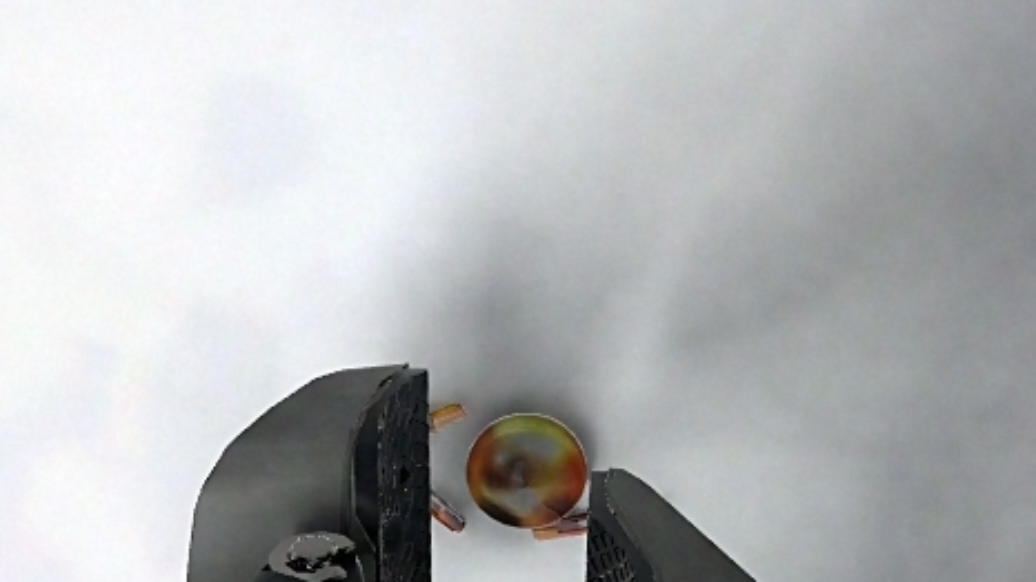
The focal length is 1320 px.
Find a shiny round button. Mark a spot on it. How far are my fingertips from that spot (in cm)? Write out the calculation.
Where the fingertips would meet: pixel (509, 503), depth ≈ 18.9 cm
Shiny round button: pixel (501, 476), depth ≈ 20.9 cm
Forward = object depth - fingertip depth = 20.9 - 18.9 = 2.0 cm
Right of the fingertips ≈ -0.1 cm
Down from the fingertips ≈ 0.2 cm
Straight-line distance = √(forward² + right² + down²) = √(2.0² + (-0.1)² + 0.2²) = 2.0 cm
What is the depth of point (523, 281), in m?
0.209
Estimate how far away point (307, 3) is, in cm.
19.9
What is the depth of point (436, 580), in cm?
22.2
